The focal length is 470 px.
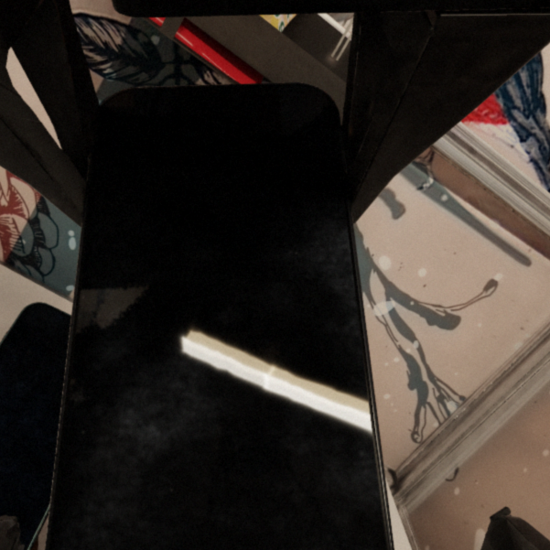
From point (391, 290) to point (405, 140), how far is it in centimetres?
55.2

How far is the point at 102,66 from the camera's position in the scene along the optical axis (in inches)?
20.06

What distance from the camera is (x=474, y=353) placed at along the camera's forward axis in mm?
677

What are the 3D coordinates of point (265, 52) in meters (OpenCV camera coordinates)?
(-0.007, -0.174, 0.367)

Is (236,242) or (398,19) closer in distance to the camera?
(398,19)

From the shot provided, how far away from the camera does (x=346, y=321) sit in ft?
0.375

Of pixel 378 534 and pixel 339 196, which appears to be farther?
pixel 339 196

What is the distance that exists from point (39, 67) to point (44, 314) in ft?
0.712

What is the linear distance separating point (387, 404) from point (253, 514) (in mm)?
642

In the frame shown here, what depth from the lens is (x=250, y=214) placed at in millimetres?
123

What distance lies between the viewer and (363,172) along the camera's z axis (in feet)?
0.378

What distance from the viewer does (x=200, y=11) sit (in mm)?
68

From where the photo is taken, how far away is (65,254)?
0.577m

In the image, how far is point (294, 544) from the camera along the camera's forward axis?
0.317ft

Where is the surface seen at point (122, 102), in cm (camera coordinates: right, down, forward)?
(-4.5, -5.1, 13.5)

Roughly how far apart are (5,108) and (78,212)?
3.9cm

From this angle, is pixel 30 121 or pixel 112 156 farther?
pixel 112 156
